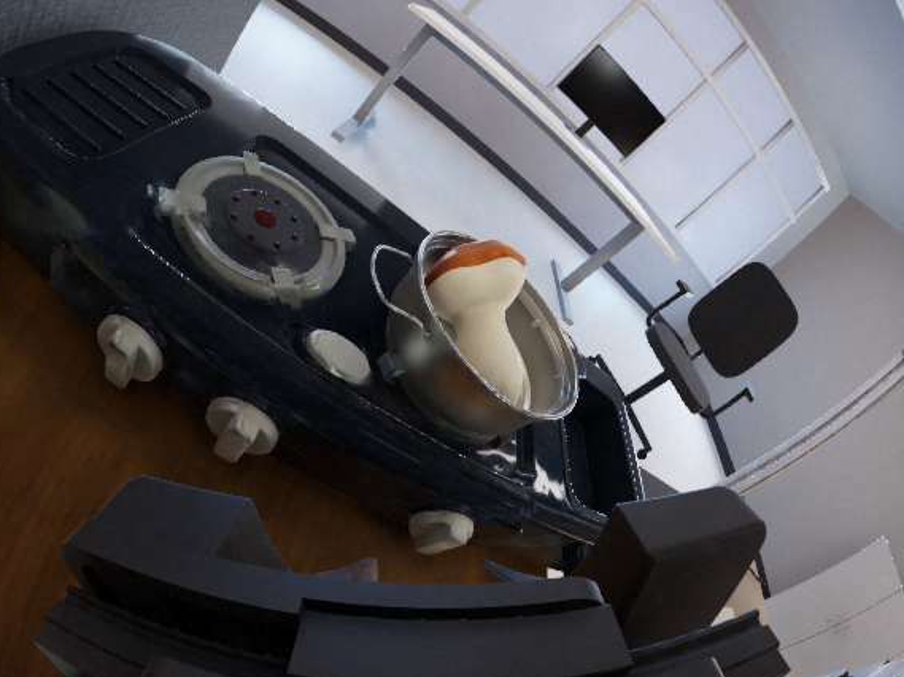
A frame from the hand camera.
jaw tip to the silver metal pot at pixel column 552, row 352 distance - 4.8 inches
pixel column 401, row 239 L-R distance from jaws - 0.6 inches to the left
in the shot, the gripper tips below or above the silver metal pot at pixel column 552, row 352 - Below
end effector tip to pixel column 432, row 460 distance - 1.7 inches
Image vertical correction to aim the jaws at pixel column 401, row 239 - Up
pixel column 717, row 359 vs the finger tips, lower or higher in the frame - Higher
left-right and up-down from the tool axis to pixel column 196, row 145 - 4.2 inches to the left and 6.1 inches up
